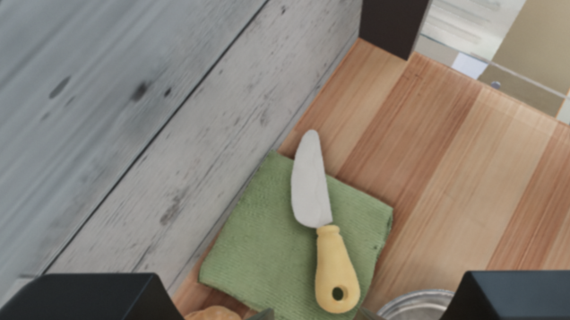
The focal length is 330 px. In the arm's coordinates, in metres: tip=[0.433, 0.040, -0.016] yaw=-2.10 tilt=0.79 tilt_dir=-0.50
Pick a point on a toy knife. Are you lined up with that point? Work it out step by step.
Toy knife: pixel (309, 182)
Spot straight below the gripper: (319, 305)
Gap right in the picture ≈ -0.006 m
Gap up in the picture ≈ 0.082 m
Picture right, in the arm's axes = (cos(yaw), sin(yaw)) = (cos(-2.10), sin(-2.10)) = (-0.505, -0.863)
Picture up, in the arm's axes = (-sin(yaw), cos(yaw)) = (0.863, -0.505)
Move = gap right × picture right + gap up × picture up = -0.006 × (-0.505, -0.863) + 0.082 × (0.863, -0.505) = (0.074, -0.036) m
Target = tip + move = (0.433, 0.040) + (0.074, -0.036) = (0.507, 0.004) m
Distance to move = √(0.074² + (-0.036)²) = 0.082 m
Lined up (within 0.02 m)? 0.082 ≥ 0.02, so no
